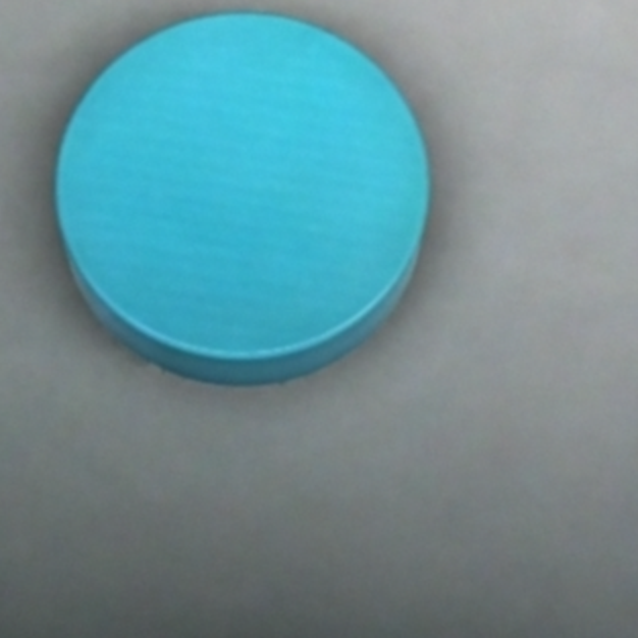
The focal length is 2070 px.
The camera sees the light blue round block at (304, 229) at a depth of 11 inches.
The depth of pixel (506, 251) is 12 inches.
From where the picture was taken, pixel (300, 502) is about 11 inches away.
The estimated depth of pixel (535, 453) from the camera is 11 inches.
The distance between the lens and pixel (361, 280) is 11 inches.
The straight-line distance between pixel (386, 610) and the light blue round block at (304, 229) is 2 inches.
